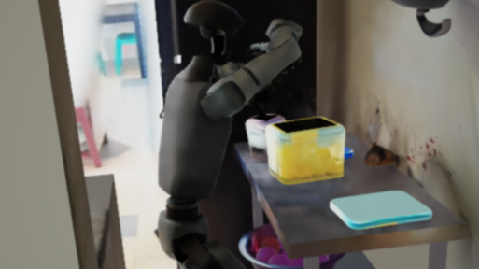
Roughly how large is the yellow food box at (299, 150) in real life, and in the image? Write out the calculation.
Real span ~ 21.1 cm
Opposite edges: (268, 155), (344, 144)
Span in pixels = sqrt((344 - 268)**2 + (155 - 144)**2) = 77 px
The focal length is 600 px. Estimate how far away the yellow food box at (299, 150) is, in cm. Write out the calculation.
Depth = focal length * real span / span in pixels = 600 * 21.1 / 77 = 164.4 cm
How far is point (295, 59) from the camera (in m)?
1.395
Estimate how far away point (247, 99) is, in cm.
135.4
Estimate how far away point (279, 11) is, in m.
1.895
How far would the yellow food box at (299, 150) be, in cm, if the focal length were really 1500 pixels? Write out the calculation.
Depth = focal length * real span / span in pixels = 1500 * 21.1 / 77 = 411.0 cm
